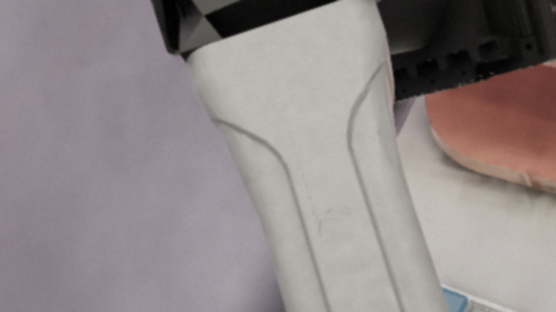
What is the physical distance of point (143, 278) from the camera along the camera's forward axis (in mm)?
694

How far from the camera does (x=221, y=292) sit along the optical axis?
0.80 metres

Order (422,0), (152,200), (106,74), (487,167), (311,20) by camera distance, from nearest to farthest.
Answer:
(311,20) < (422,0) < (106,74) < (152,200) < (487,167)

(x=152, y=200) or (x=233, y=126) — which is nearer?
(x=233, y=126)

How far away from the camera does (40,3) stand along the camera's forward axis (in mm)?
542

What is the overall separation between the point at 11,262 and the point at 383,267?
34.4 centimetres

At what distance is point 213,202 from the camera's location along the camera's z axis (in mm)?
761

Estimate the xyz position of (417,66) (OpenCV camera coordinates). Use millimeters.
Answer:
(70, -45, 472)

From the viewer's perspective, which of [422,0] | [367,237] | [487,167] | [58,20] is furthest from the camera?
[487,167]

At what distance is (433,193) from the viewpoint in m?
0.90

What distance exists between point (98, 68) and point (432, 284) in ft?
1.21

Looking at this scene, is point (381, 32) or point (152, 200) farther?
point (152, 200)

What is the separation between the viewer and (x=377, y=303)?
27.6cm

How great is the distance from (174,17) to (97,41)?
10.12 inches

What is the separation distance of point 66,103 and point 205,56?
292 mm

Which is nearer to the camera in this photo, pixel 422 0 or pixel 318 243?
pixel 318 243

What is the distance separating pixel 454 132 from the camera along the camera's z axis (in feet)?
2.96

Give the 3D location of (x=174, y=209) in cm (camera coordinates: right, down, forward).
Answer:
(-7.7, 4.0, 71.1)

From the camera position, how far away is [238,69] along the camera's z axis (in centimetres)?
30.4

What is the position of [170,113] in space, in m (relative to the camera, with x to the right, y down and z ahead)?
(-0.077, -0.031, 0.680)

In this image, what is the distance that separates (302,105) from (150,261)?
0.42 metres

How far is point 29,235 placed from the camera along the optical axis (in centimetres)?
57.5

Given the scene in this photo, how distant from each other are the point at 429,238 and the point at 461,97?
0.15m
